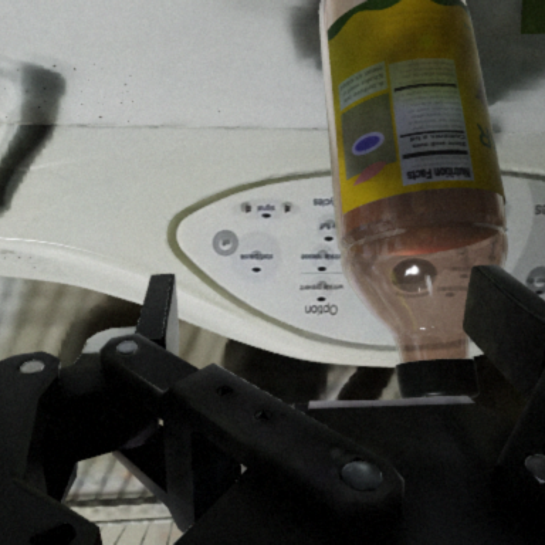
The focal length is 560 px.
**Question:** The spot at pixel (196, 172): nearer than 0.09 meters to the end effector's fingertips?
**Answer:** no

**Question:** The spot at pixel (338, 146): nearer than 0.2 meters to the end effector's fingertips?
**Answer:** yes

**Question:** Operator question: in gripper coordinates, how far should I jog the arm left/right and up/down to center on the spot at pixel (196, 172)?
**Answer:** 0.040 meters to the left and 0.021 meters down

